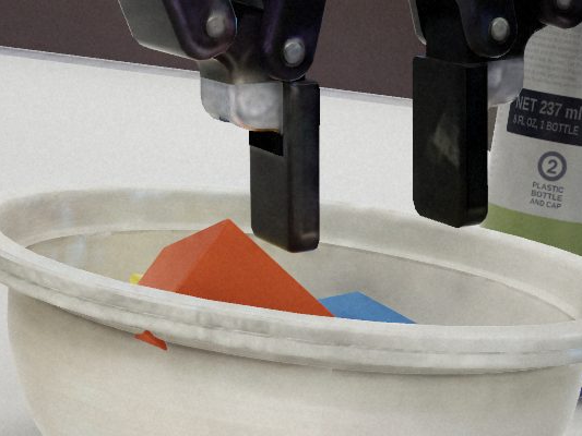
Question: Checking: how far is the spot at (358, 98) from my camera right now? Report lengths in inches. Number only.
Answer: 57.8

Question: Find the depth of the spot at (497, 352). Report lengths in inches. Number only.
Answer: 11.7

Question: Looking at this photo, what's the depth of the spot at (342, 375)? Report lengths in inches. Number only.
Answer: 11.9

Question: Which of the spot at (181, 188) and the spot at (139, 67) is at the front, depth-wise?
Answer: spot at (181, 188)

